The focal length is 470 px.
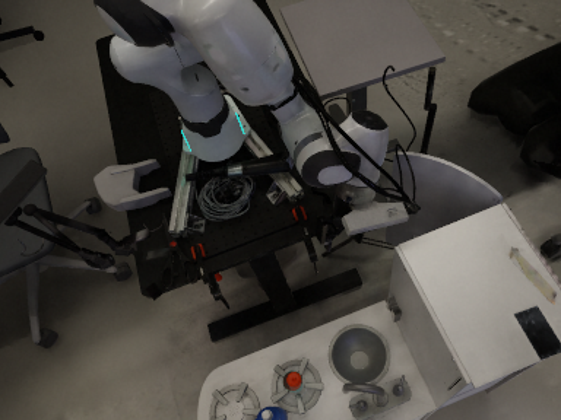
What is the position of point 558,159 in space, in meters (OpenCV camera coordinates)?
(1.070, -0.194, 1.747)

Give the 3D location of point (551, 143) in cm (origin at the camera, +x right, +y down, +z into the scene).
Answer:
(105.3, -25.8, 176.7)

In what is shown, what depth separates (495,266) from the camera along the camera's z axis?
90.8cm

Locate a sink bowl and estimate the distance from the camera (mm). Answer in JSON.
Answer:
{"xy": [365, 353], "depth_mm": 1291}

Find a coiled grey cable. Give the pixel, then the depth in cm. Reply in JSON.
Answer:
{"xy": [205, 190], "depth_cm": 121.3}

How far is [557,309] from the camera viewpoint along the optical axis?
0.850 m

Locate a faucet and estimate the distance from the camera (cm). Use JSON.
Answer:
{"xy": [346, 390], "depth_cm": 106.5}

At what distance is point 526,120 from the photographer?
6.128ft

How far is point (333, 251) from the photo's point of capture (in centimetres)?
181.3

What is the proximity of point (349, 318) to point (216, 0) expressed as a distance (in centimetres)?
93.3

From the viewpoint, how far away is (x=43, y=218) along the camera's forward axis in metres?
1.032

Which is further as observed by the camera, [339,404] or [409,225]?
[409,225]

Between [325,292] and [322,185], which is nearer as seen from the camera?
[322,185]

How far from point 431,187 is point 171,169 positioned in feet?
2.262

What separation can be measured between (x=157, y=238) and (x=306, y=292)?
0.737 m

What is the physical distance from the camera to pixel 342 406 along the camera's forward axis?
1.180 m

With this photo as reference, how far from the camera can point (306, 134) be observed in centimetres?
85.5

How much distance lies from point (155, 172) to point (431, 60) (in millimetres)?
907

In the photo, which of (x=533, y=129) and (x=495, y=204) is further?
(x=533, y=129)

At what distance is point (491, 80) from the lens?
1.962m
